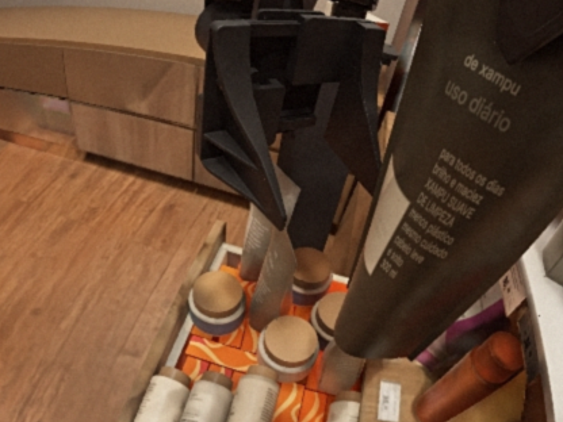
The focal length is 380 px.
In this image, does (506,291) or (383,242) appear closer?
(383,242)

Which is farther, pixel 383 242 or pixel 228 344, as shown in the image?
pixel 228 344

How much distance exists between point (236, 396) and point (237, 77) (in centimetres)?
41.0

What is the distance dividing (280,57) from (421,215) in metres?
0.157

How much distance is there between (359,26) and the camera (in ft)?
0.776

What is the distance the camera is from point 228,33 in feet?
0.626

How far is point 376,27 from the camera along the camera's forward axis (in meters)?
0.237

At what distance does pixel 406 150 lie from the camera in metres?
0.161

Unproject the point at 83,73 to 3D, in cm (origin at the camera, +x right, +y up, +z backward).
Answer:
(-80.4, 55.5, -134.0)

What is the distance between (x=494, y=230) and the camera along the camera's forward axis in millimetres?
135

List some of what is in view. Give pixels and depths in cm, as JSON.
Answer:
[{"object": "round jar", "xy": [283, 373], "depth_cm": 49.8}]

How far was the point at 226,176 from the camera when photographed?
248 mm

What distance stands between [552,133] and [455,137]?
1.49 inches

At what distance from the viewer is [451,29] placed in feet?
0.424

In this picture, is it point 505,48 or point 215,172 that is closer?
point 505,48

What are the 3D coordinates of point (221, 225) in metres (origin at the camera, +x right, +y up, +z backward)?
(-0.112, -0.026, -0.705)

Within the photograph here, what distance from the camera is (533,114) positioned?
0.350 ft

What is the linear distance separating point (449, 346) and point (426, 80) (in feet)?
1.330
